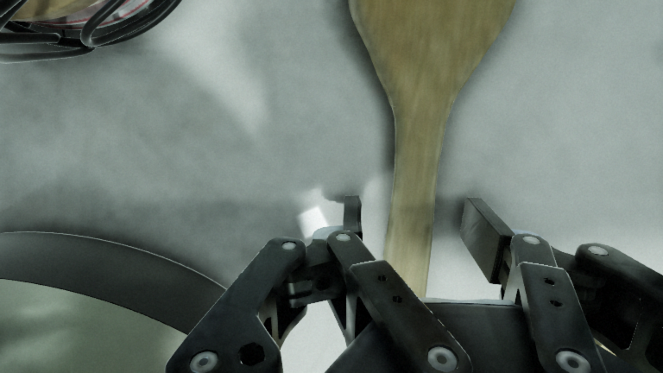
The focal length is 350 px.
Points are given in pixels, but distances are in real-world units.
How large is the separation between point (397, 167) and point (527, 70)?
65 mm

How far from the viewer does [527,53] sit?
141mm

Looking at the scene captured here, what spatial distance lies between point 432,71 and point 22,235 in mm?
199

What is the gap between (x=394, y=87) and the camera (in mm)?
139

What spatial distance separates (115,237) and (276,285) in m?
0.12

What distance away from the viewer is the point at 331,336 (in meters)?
0.20

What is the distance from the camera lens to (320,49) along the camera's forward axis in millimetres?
140

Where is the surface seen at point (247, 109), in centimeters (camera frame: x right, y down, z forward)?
(-3.6, -3.3, 14.9)

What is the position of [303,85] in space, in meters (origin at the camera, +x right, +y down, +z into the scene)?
(-0.012, -0.042, 0.145)

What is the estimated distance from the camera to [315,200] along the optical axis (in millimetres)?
165

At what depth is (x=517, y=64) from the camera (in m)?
0.14

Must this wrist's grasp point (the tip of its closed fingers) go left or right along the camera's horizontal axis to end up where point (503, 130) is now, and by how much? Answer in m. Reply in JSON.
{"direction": "right", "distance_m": 0.038}

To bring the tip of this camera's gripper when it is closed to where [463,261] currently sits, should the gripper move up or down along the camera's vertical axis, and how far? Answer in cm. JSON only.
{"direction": "down", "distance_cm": 2.5}

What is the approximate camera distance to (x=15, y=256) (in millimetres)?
145

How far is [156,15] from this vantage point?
0.12m

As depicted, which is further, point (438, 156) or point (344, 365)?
point (438, 156)

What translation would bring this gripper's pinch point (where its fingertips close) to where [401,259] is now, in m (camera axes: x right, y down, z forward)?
(-0.003, 0.023, 0.001)

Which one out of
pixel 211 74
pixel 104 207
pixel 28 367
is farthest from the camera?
pixel 104 207

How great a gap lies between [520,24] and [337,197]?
10.2 centimetres

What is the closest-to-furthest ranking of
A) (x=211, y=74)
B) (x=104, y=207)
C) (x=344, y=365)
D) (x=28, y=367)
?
1. (x=344, y=365)
2. (x=28, y=367)
3. (x=211, y=74)
4. (x=104, y=207)

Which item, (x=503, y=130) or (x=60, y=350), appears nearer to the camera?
(x=60, y=350)

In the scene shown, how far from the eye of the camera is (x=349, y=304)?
10.3cm

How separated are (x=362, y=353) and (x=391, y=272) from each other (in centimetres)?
2.4

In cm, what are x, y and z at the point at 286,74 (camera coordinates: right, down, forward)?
(-1.9, -4.6, 14.4)

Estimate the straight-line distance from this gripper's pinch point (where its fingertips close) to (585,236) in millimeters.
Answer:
89

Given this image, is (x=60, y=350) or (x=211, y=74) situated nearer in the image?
(x=60, y=350)

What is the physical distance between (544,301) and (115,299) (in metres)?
0.15
